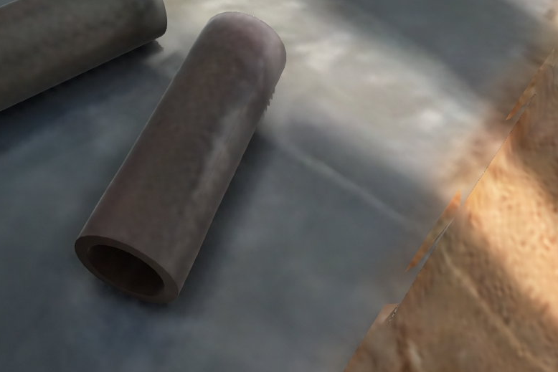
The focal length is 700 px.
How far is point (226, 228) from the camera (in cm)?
18.3
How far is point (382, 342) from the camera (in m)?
0.164
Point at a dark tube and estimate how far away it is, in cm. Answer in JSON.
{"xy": [207, 140], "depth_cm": 16.8}
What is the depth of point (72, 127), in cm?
20.3
